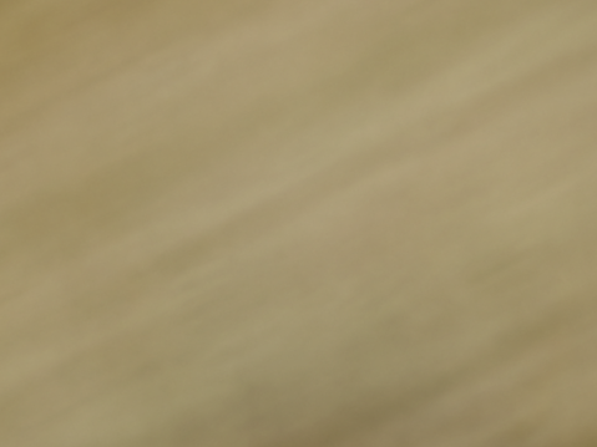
The photo places the spot at pixel (246, 14) at a depth of 18 centimetres.
The distance separating the spot at pixel (246, 14) and the spot at pixel (344, 441) is roughly 9 centimetres.
Seen from the camera, the spot at pixel (404, 140) lies at a depth of 18 centimetres.
In this image, the depth of the spot at pixel (36, 111) is roughly 18 centimetres.
From the lens, the spot at pixel (344, 441) is about 18 centimetres away.
